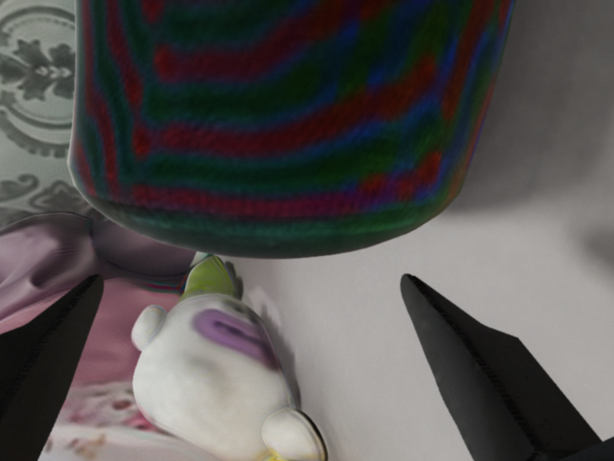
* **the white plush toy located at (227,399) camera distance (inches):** 12.3
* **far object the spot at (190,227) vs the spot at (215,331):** spot at (215,331)
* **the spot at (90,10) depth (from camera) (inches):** 4.1
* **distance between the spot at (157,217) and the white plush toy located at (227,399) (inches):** 9.5
